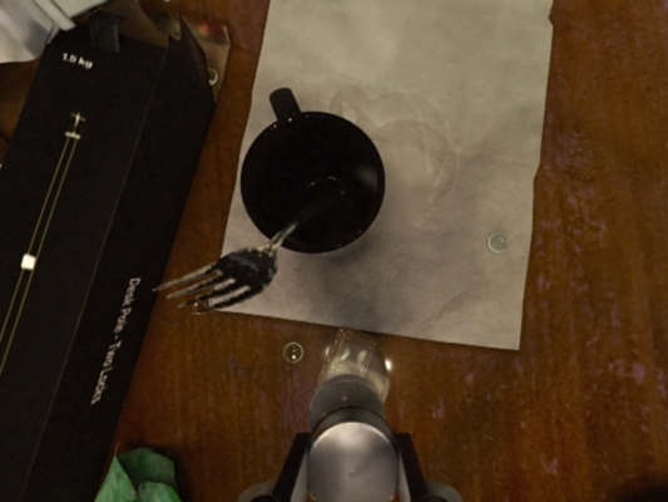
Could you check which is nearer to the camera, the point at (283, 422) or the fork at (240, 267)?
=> The fork at (240, 267)
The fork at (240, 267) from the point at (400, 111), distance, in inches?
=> Around 8.4 inches
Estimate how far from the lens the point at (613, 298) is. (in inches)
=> Around 8.5 inches
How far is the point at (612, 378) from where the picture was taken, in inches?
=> Around 8.4 inches
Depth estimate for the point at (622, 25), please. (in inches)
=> Around 9.0 inches
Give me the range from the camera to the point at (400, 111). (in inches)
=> Around 9.7 inches
